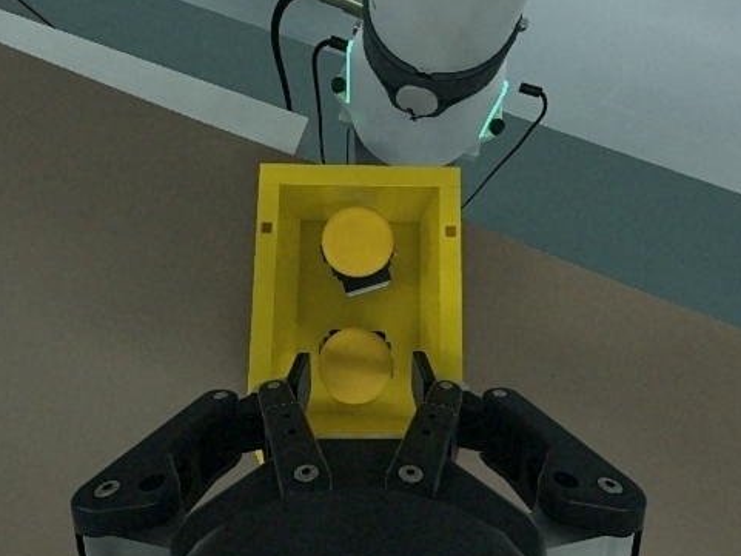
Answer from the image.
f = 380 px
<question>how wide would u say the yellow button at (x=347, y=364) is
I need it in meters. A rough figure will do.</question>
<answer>approximately 0.04 m</answer>
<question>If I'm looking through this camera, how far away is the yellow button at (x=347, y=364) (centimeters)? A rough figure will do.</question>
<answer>approximately 20 cm</answer>
